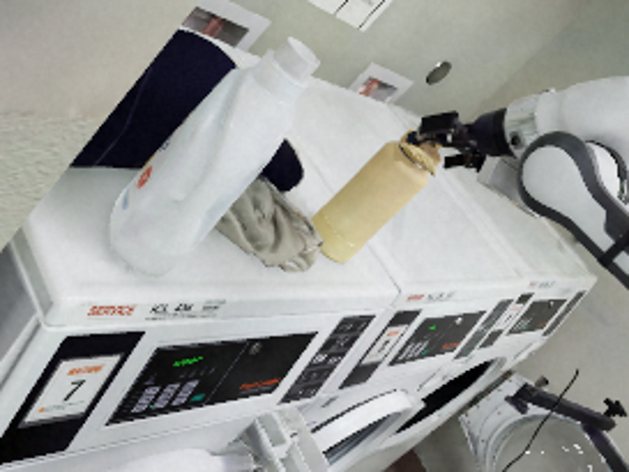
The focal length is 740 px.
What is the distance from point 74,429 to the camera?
90.8 cm

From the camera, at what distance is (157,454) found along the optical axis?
1.140 meters

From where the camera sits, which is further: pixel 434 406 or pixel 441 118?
pixel 434 406

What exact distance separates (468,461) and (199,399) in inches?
79.26

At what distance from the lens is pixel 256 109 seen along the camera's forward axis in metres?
0.775

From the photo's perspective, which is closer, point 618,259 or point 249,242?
point 618,259

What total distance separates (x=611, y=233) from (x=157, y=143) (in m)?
0.549

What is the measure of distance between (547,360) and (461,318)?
46.73 inches

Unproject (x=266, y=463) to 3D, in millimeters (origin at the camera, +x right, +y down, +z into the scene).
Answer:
(-80, 378, 1292)

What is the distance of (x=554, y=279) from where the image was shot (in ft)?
6.745

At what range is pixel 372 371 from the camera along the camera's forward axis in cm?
148.1

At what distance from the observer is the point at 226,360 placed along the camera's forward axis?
103.8 centimetres

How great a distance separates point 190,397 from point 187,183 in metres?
0.363

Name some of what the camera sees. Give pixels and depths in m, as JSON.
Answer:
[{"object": "yellow water bottle", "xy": [374, 178], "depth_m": 1.130}, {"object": "washer detergent drawer", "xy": [302, 461], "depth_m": 1.292}, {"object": "translucent white detergent jug", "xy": [256, 120], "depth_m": 0.770}]

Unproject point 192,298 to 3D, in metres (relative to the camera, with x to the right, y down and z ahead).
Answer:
(-0.142, 0.070, 0.881)

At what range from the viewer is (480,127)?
101.3cm

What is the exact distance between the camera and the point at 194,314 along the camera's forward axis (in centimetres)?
90.5

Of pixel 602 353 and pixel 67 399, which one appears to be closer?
pixel 67 399
